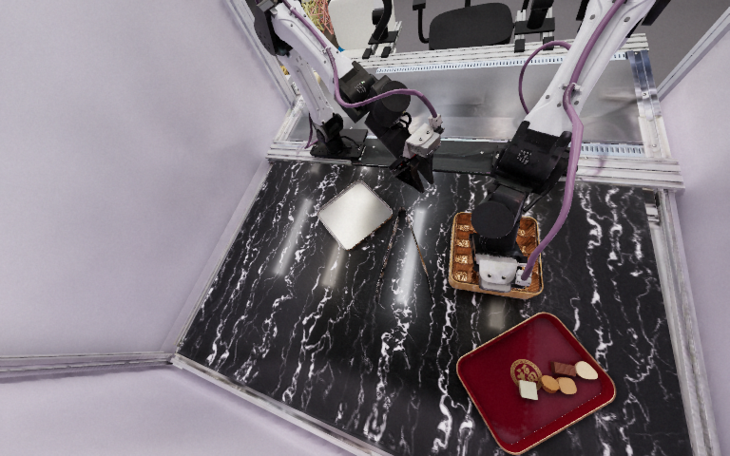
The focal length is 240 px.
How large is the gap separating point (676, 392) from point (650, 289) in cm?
18.5

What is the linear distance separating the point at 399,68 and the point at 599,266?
967 mm

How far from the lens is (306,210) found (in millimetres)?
796

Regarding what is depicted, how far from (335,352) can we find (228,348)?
30.9cm

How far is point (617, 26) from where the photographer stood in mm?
282

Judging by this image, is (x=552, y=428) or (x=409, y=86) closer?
(x=552, y=428)

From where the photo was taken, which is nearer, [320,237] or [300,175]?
[320,237]

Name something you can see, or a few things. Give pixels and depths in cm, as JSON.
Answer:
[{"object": "tin lid", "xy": [358, 201], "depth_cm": 76.0}, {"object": "red tray", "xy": [506, 408], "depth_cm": 46.4}, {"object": "gold box", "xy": [472, 287], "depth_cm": 53.8}]

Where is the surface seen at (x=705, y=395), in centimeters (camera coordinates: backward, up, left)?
(-42.6, -30.1, -61.1)

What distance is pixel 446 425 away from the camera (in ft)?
1.56

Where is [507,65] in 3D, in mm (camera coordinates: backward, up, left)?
(-864, 592, -516)

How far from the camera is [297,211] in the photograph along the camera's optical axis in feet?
2.64

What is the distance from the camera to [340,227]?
0.73 metres

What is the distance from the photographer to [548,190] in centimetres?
34.7

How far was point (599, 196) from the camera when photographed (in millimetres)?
598

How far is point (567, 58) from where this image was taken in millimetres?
309

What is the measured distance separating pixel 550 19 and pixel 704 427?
1241 millimetres

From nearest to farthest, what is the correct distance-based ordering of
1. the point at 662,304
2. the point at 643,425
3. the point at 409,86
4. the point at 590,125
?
the point at 643,425, the point at 662,304, the point at 590,125, the point at 409,86
